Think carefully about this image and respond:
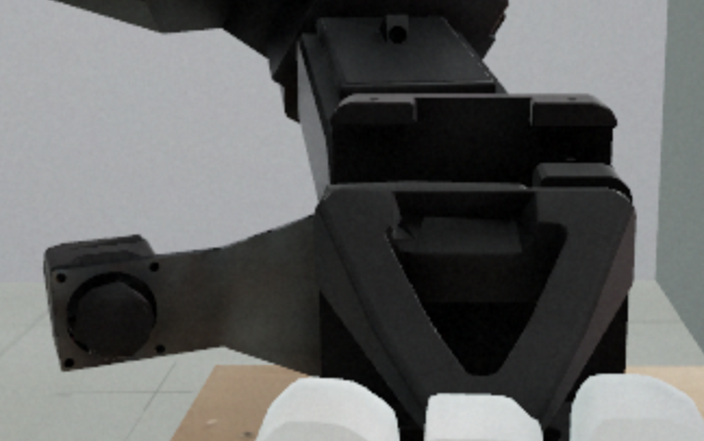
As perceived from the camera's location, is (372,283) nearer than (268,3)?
Yes

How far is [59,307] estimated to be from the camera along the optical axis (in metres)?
0.25

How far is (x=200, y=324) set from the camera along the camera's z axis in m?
0.26

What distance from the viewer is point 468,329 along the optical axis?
25.2cm

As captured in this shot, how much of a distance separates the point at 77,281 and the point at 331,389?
0.11 meters

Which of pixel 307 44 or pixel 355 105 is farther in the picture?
pixel 307 44

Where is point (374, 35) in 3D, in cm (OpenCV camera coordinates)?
(1.0, -8.1, 46.0)

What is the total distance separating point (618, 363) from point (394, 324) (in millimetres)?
70

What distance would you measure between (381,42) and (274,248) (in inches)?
8.40

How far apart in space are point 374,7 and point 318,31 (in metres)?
0.03

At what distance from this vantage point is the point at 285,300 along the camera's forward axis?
261 mm

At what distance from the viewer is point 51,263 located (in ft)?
0.83

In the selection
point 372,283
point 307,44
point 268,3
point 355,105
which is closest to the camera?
point 372,283

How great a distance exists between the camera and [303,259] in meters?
0.26

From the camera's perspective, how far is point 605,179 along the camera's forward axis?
8.58 inches

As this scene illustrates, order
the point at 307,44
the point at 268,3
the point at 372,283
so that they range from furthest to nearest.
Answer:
the point at 268,3 → the point at 307,44 → the point at 372,283

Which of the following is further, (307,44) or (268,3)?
(268,3)

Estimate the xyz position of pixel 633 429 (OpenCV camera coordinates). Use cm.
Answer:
(4.0, 3.0, 14.5)

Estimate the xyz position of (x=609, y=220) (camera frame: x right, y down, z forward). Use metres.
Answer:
(0.052, 0.000, 0.206)

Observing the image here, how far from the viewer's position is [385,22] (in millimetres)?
449

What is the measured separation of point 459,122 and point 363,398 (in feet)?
0.32

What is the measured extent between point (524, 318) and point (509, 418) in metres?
0.10

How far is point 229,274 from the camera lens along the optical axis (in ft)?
0.85
